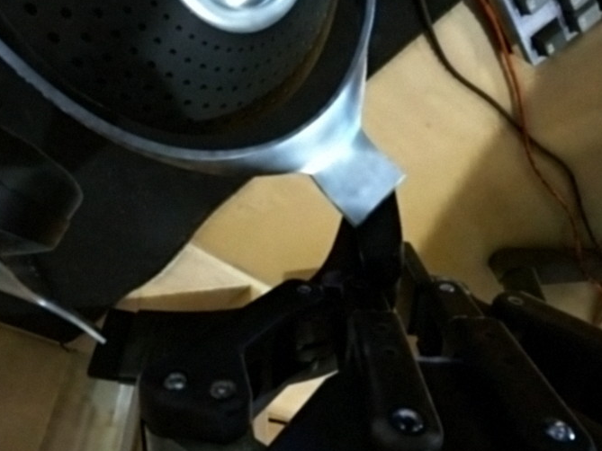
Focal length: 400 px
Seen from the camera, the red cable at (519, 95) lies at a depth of 0.345 metres.
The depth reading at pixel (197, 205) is 0.392 metres.
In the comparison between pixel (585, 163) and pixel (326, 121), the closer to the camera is pixel (326, 121).
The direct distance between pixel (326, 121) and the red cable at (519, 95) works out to 0.303 metres.
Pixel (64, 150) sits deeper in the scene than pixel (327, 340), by 0.215 metres.
